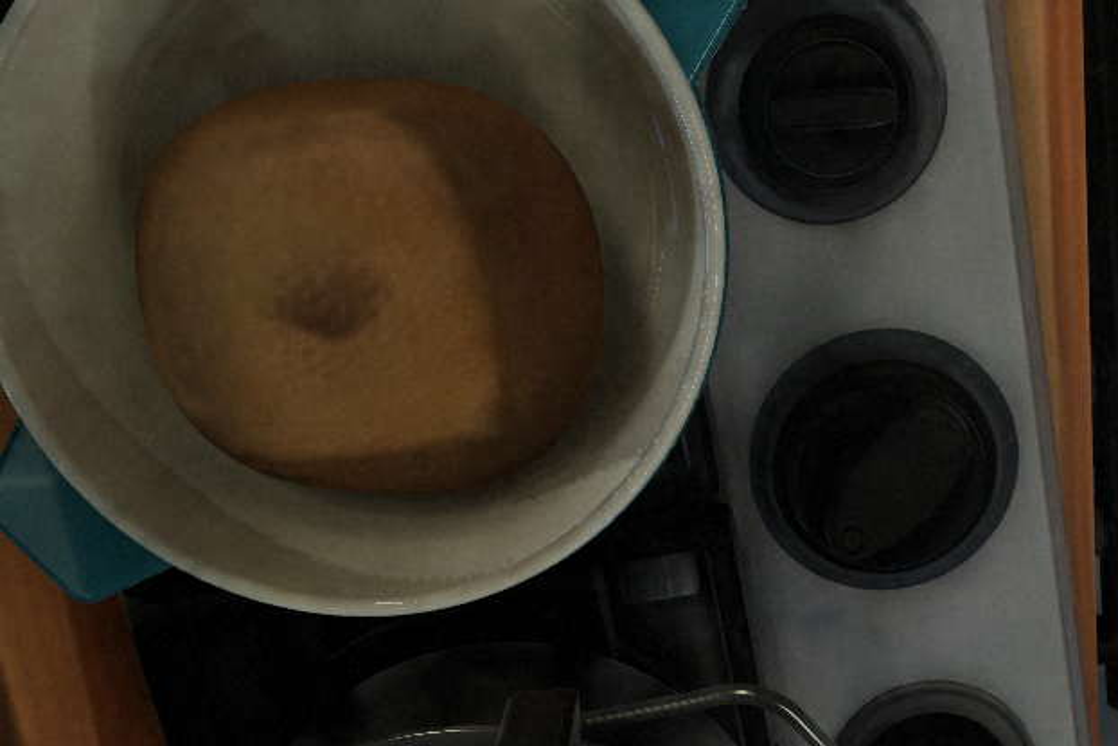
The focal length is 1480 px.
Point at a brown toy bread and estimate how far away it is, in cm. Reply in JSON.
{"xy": [416, 239], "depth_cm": 24.5}
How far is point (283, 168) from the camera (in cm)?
24.3
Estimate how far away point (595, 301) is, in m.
0.27
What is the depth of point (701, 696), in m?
0.27
